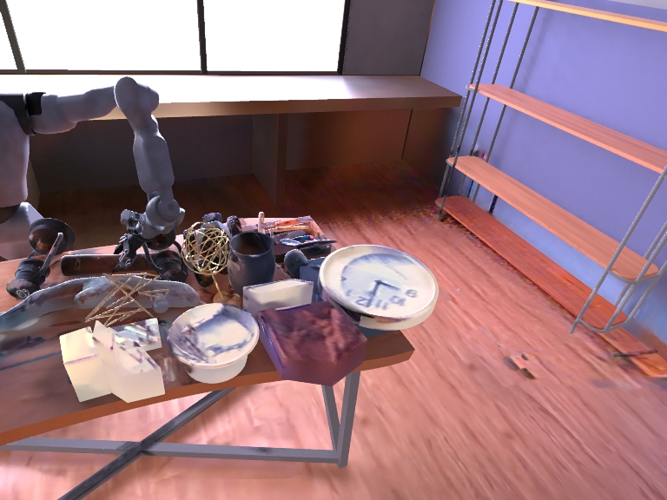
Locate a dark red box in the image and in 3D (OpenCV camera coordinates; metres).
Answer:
(323, 358), at (-0.026, 0.282, 1.122)

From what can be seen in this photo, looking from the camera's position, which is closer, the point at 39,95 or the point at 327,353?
the point at 327,353

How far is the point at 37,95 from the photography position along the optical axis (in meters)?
1.350

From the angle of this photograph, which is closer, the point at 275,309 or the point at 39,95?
the point at 275,309

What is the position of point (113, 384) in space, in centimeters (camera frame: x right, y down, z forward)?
(-53.2, 32.4, 104.8)

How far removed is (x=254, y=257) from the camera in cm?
130.8

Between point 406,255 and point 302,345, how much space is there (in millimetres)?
548

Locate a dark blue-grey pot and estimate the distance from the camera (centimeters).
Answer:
(263, 255), 132.1 centimeters

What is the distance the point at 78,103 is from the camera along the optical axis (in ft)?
4.340

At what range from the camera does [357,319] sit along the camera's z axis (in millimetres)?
1254

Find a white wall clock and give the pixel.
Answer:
[373, 280]

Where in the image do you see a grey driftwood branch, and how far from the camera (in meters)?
(65, 297), 1.246 meters

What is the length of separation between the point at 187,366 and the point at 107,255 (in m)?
0.536

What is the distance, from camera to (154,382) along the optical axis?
105.8 centimetres

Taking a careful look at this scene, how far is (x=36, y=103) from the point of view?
4.432 ft

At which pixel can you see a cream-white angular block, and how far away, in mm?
[92, 357], 983 mm

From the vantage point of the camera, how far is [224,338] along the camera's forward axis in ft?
3.864

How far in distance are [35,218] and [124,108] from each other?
0.663 m

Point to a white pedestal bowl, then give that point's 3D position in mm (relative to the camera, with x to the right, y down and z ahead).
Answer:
(204,333), at (-351, 228, 1180)

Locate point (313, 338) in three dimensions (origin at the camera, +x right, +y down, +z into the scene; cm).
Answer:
(-5.3, 23.9, 117.8)

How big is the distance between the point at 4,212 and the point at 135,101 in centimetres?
65.4

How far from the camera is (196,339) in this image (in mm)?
1157
